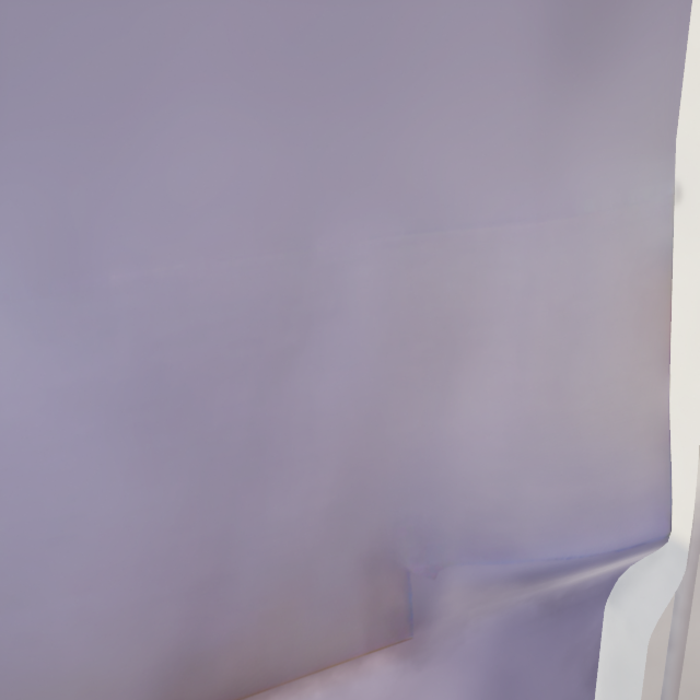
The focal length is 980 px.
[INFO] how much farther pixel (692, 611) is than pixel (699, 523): 1.20 m
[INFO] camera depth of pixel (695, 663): 2.33 m
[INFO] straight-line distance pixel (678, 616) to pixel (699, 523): 0.15 m
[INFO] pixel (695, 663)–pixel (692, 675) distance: 0.05 m
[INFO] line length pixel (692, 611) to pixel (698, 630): 0.08 m
